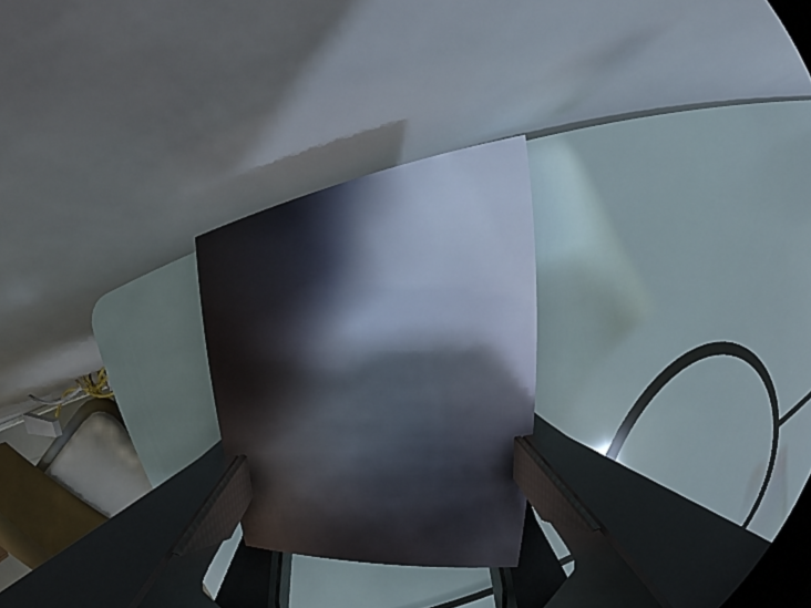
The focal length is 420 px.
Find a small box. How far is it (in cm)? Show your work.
Location: (356, 452)
Opposite edges: (210, 374), (536, 349)
Apparent span = sqrt((536 - 210)^2 + (374 - 349)^2) = 327 px
Real span ≈ 5.7 cm
Depth = focal length * real span / apparent span = 420 * 5.7 / 327 = 7.3 cm
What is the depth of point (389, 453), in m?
0.070
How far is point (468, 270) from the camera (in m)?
0.067
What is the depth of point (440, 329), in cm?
6.8
